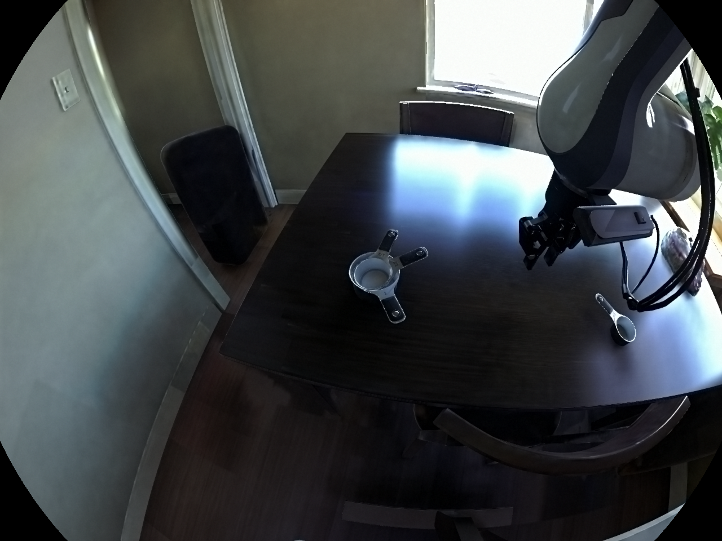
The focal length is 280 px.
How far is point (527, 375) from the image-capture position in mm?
365

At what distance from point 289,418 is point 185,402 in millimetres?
567

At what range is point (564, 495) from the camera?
0.65m

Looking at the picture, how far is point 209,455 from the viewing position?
0.90 metres

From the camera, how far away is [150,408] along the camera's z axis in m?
0.87

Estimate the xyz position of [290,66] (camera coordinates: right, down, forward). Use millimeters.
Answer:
(-387, -1128, 1192)

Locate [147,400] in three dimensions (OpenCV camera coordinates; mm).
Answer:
(-942, 576, 860)

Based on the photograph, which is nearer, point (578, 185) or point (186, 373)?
point (578, 185)

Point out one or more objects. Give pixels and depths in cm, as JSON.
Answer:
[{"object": "chair", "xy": [496, 430], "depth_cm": 54.5}, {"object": "black suitcase", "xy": [198, 180], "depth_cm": 111.1}, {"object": "small silver container", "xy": [626, 327], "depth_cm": 36.9}, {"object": "largest metal cup", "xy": [372, 296], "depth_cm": 45.8}]

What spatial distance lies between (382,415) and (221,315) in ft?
3.27

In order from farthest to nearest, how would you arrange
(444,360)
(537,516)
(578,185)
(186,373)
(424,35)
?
1. (186,373)
2. (424,35)
3. (537,516)
4. (444,360)
5. (578,185)

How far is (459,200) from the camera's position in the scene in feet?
2.15

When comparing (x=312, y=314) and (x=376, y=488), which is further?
(x=376, y=488)

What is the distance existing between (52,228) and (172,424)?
1034 mm

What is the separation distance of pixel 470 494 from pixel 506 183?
1126 mm

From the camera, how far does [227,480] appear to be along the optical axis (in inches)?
32.83

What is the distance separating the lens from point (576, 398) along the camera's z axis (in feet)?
1.05

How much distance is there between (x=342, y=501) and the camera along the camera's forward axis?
2.603ft
